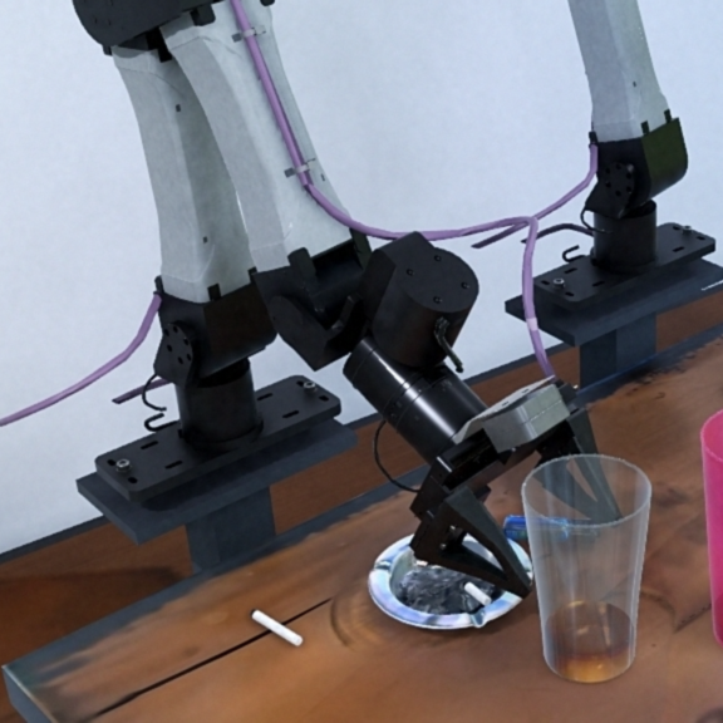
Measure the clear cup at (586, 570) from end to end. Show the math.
Real size ≈ 15.2 cm
Opposite edges: (586, 454), (586, 682)
Apparent size = 682 - 454 = 228 px
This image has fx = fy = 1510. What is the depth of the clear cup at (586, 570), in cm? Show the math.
Depth = focal length * real size / apparent size = 1510 * 15.2 / 228 = 100.7 cm
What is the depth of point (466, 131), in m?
1.943
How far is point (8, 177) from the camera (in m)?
1.555
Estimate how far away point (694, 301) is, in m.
2.145
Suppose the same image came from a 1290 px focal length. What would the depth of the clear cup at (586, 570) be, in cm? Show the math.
Depth = focal length * real size / apparent size = 1290 * 15.2 / 228 = 86.0 cm
